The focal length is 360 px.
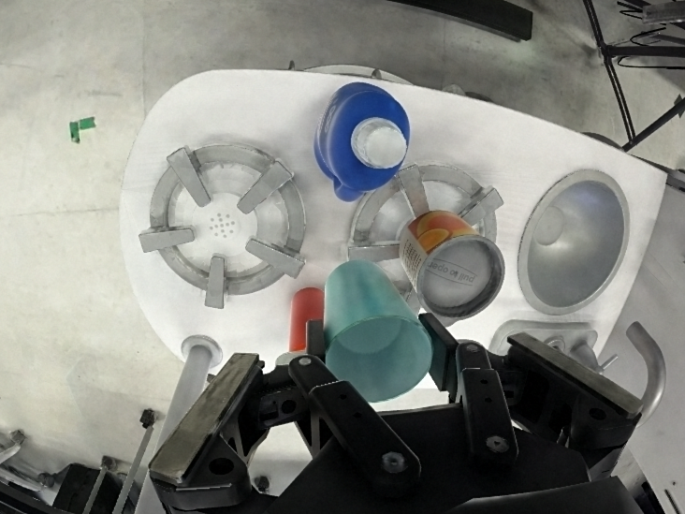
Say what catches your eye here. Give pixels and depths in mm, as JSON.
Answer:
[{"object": "grey faucet spout", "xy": [648, 349], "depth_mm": 235}, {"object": "gray sink bowl", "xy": [565, 231], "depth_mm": 388}]

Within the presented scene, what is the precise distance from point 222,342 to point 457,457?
0.30 m

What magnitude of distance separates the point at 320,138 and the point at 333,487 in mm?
187

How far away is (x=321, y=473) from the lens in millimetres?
73

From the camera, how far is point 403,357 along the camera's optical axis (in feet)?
0.56

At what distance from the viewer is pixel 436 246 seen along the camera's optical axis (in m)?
0.23

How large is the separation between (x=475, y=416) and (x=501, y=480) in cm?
1.9

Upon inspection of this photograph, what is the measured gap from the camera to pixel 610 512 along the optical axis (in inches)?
1.25

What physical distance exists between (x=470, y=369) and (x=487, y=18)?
29.50 inches

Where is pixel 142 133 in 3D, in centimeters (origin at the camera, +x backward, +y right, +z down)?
(-24.9, -15.8, -10.4)

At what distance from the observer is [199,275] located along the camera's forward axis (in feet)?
0.96

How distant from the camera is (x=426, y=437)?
84mm

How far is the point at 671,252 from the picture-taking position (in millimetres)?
301

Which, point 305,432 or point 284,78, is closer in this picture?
point 305,432

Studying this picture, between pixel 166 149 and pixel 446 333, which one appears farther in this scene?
pixel 166 149

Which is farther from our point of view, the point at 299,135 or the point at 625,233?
the point at 625,233

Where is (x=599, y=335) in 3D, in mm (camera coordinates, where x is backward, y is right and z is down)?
(-388, 344, 94)

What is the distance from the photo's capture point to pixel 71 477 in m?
1.04
